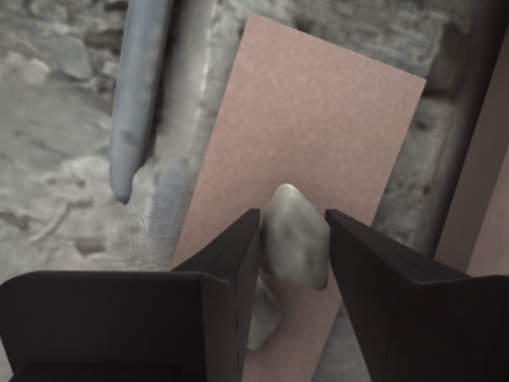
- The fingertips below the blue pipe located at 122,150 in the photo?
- Yes.
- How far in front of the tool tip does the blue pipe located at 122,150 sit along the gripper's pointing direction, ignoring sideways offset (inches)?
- 1.5 inches.
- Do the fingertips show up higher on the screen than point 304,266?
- Yes.
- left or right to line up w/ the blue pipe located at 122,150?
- Hmm, left.
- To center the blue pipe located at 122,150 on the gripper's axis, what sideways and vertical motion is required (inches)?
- Go 3.2 inches left and 0.7 inches up.
